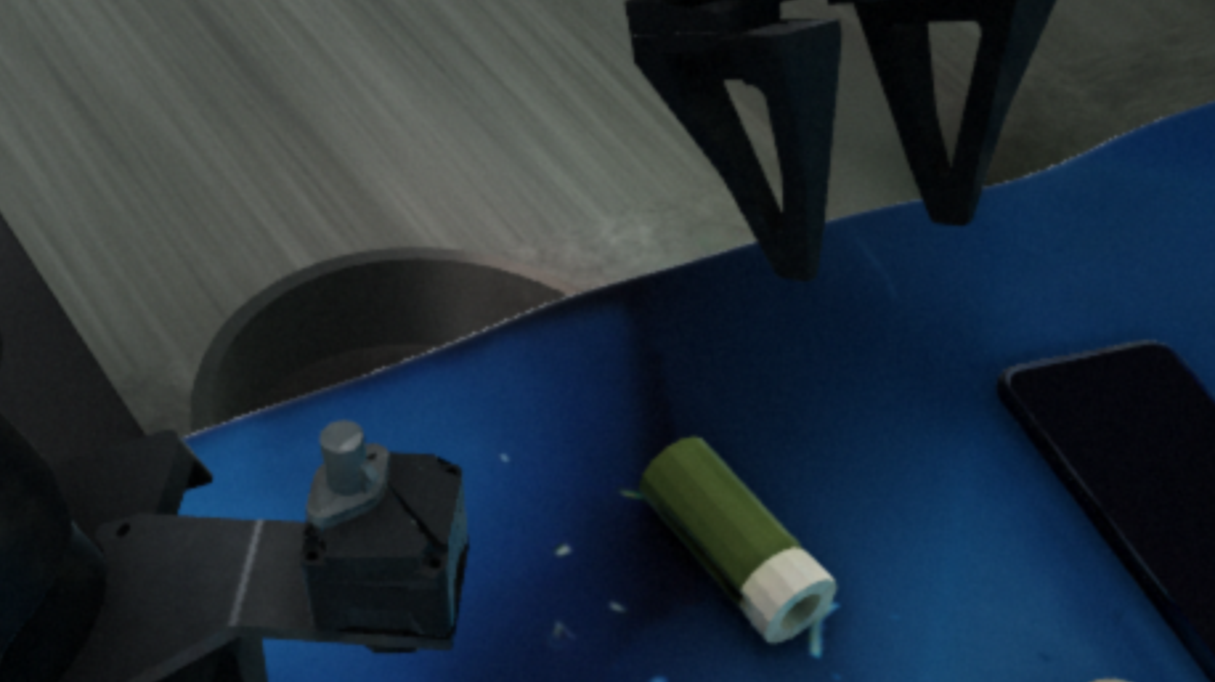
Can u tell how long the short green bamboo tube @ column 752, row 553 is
68 mm
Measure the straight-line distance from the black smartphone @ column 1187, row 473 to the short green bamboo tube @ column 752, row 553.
175 mm
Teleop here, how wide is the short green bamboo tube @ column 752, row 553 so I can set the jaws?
26 mm
